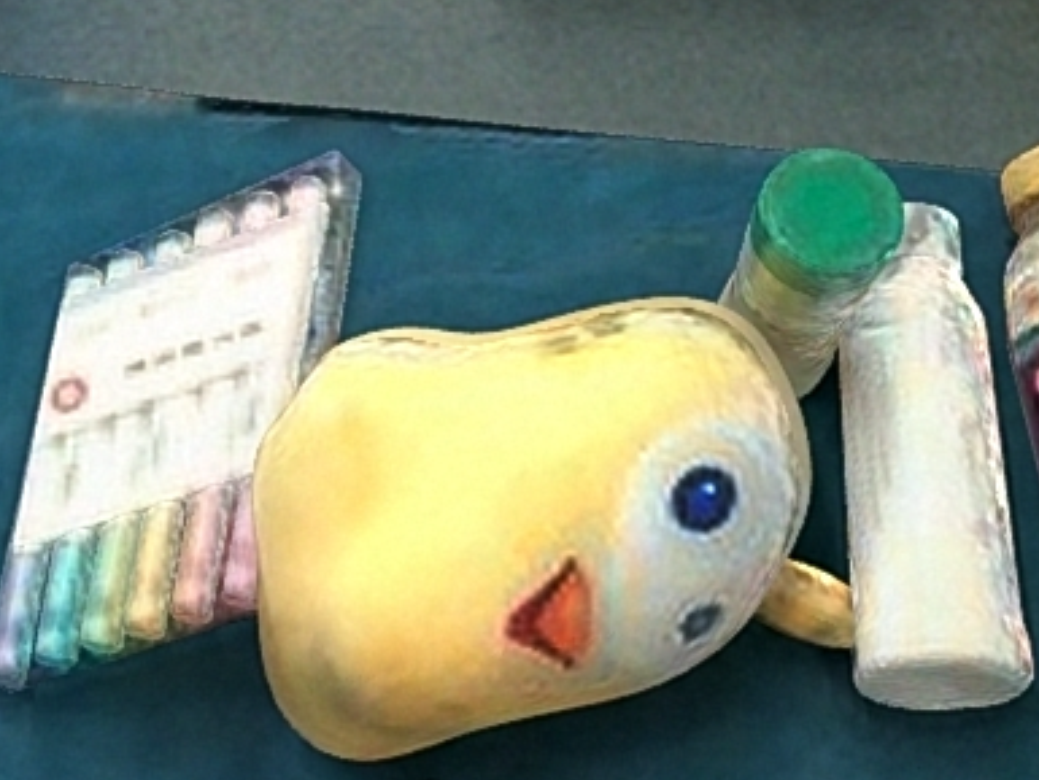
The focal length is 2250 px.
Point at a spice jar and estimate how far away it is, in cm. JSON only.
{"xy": [781, 284], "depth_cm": 66.4}
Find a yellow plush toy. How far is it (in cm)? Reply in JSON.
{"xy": [554, 487], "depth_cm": 62.2}
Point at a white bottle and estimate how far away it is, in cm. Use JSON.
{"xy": [908, 346], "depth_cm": 69.3}
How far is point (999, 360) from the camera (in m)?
0.740
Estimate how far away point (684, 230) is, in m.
0.764
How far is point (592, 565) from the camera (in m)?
0.617
